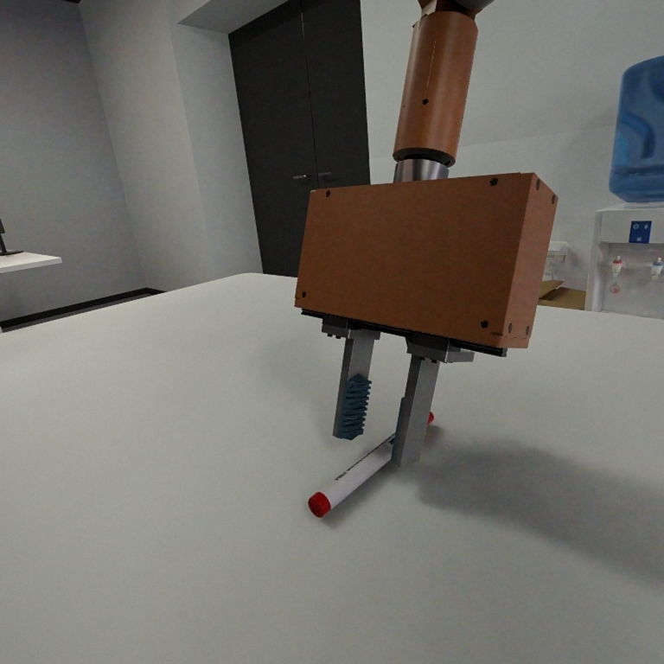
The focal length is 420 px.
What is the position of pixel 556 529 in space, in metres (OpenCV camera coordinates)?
(0.121, 0.107, 0.226)

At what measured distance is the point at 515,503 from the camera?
24.6cm

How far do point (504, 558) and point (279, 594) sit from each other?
0.114m

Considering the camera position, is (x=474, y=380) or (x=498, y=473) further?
(x=474, y=380)

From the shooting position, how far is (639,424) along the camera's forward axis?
307mm

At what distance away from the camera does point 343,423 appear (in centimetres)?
28.9

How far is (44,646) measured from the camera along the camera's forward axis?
0.191 metres

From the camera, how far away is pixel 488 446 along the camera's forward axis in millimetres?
299

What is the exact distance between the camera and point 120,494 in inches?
11.27

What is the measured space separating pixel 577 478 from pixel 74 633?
28.5cm

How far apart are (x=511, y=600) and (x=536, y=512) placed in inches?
2.44

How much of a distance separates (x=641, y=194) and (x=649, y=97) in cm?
26.8

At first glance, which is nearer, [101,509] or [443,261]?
[443,261]

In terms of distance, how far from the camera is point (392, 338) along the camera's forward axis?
521mm

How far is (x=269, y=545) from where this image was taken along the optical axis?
23.3cm

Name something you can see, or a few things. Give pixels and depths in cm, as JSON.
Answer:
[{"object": "white marker", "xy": [338, 487], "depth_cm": 25.6}]

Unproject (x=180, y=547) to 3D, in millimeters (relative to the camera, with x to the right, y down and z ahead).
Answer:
(-86, 123, 238)

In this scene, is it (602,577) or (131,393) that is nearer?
(602,577)
